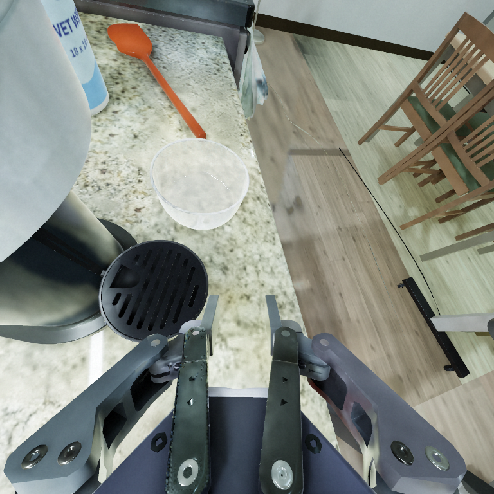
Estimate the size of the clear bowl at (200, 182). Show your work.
Real span ≈ 11.9 cm
Edges: (152, 159), (240, 203)
Span in pixels = √((240 − 152)² + (203 − 159)²) = 98 px
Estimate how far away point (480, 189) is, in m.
1.19
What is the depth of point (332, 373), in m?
0.11
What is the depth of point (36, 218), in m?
0.06
